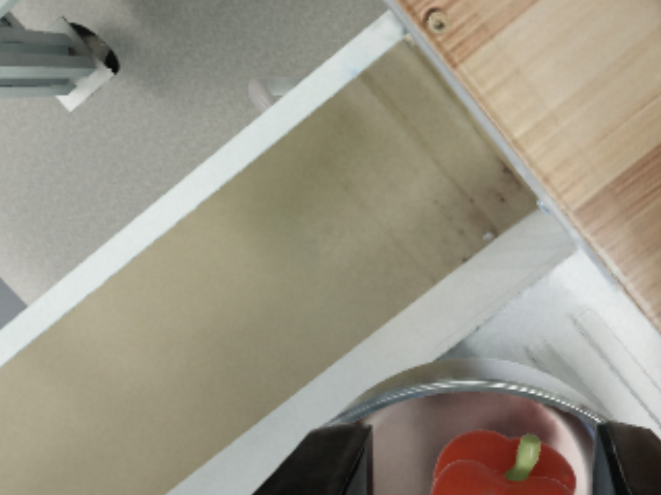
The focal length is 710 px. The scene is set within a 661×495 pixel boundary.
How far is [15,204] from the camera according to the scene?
837 mm

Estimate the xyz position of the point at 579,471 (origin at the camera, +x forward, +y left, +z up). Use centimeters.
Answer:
(21.8, -7.9, -7.1)

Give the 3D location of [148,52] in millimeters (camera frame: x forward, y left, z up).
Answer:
(771, 173, 197)

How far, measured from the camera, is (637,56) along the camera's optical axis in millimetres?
206

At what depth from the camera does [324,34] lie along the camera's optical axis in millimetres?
730

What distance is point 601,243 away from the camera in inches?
8.73

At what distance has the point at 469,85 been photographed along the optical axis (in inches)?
8.62

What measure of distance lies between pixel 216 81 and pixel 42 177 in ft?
0.685

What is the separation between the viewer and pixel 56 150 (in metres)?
0.814

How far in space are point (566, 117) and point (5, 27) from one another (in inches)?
20.62

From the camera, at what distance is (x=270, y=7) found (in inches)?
28.93

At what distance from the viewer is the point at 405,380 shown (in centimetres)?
19.0

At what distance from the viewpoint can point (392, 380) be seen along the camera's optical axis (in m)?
0.197

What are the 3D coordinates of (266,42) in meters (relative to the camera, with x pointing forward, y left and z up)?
(0.744, 0.058, 0.207)

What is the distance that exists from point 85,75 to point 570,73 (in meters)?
0.566
